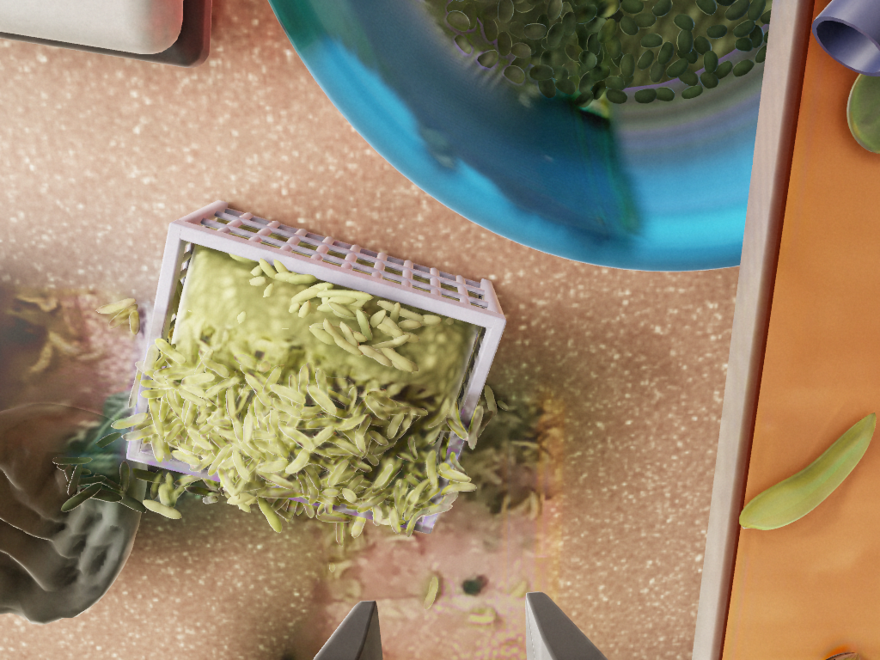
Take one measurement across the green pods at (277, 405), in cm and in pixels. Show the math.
True size: about 29.3 cm
Opposite edges: (264, 515), (295, 272)
Size in pixels = sqrt((295 - 264)^2 + (515 - 272)^2) = 245 px
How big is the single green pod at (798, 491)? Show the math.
True size: about 4.0 cm
Opposite edges: (749, 528), (871, 439)
Size in pixels = sqrt((871 - 749)^2 + (528 - 439)^2) = 151 px
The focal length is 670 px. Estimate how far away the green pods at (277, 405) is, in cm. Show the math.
Depth = focal length * true size / size in pixels = 670 * 29.3 / 245 = 80.1 cm
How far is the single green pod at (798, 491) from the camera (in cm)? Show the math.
Depth = focal length * true size / size in pixels = 670 * 4.0 / 151 = 17.7 cm
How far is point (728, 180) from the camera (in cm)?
36.3
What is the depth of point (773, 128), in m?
0.164
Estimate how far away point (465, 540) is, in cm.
109.4
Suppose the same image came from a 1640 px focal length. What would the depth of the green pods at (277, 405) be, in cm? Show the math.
Depth = focal length * true size / size in pixels = 1640 * 29.3 / 245 = 196.1 cm
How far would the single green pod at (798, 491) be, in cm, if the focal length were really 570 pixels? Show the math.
Depth = focal length * true size / size in pixels = 570 * 4.0 / 151 = 15.1 cm
